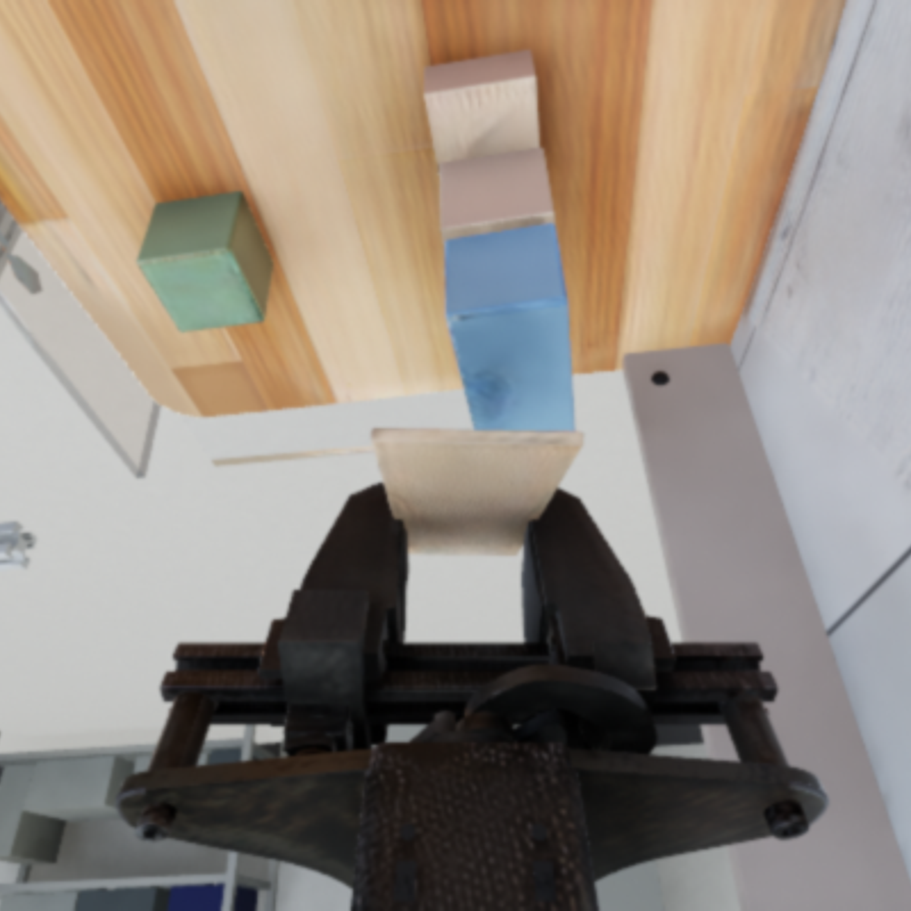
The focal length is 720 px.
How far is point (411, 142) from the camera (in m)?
0.214
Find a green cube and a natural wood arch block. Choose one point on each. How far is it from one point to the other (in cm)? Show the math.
Green cube: at (190, 240), depth ≈ 21.3 cm
Natural wood arch block: at (520, 203), depth ≈ 18.7 cm
Gap in the image plane ≈ 9.5 cm
Depth gap = 21.3 - 18.7 = 2.6 cm
Total distance = √(gap in the image plane² + depth gap²) = √(9.5² + 2.6²) = 9.8 cm
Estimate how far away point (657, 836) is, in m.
0.108
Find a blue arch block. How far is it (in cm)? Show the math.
Location: (527, 367)
Edges: (451, 335), (569, 326)
Size in pixels = √((569 - 451)² + (335 - 326)²) = 118 px
Actual size ≈ 2.9 cm
Distance = focal length × actual size / size in pixels = 720 × 2.9 / 118 = 17.7 cm
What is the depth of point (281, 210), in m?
0.232
